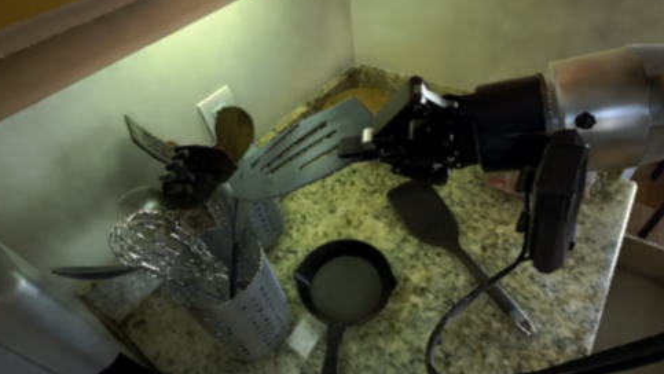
Input: Nearer to camera: the pasta fork at <187, 194>, or the black round pan at <355, 271>? Reply in plain English.
Output: Out of the pasta fork at <187, 194> and the black round pan at <355, 271>, closest to the camera is the pasta fork.
Input: Nearer to camera: the spot at <352, 158>, or the black spatula at <441, 226>? Reply in plain English.
Output: Out of the spot at <352, 158> and the black spatula at <441, 226>, closest to the camera is the spot at <352, 158>.
Input: Nearer to camera: the spot at <450, 286>, or the slotted turner at <288, 182>? Reply in plain English.
Output: Out of the spot at <450, 286> and the slotted turner at <288, 182>, closest to the camera is the slotted turner at <288, 182>.
